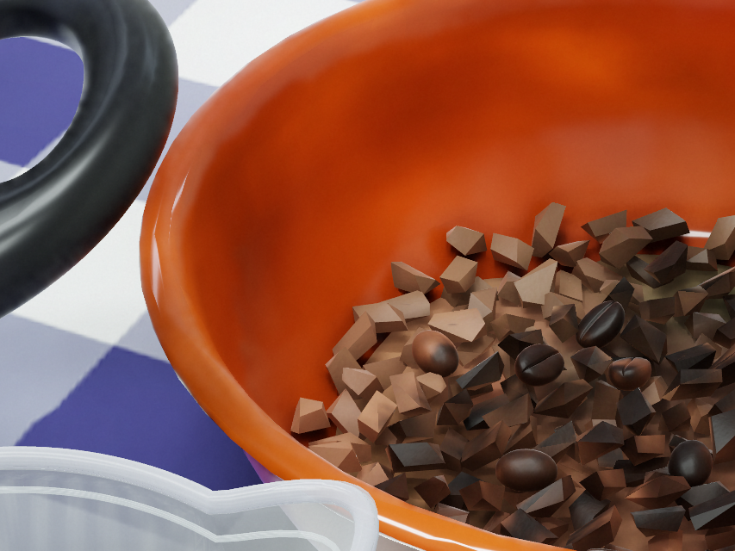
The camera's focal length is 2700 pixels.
Q: Find the distance between the point at [612, 179] and the camera.
A: 19.3 inches.
Q: The coffee bean at [516, 477] from the point at [34, 130], distance?
A: 6.0 inches.
Q: The point at [103, 119]: less than 9.5 inches from camera? Reply YES or NO.
A: NO.
Q: How far apart, point to point, are the point at [103, 119] and the point at [612, 179]?
A: 6.7 inches.
Q: The point at [150, 217] and the point at [89, 54]: distance?
A: 2.8 inches.
Q: Give me the range from the camera to the coffee bean at [516, 477].
A: 17.0 inches.
Q: Is the point at [89, 54] farther from the camera than the point at [150, 217], or is it the other way around?
A: The point at [150, 217].
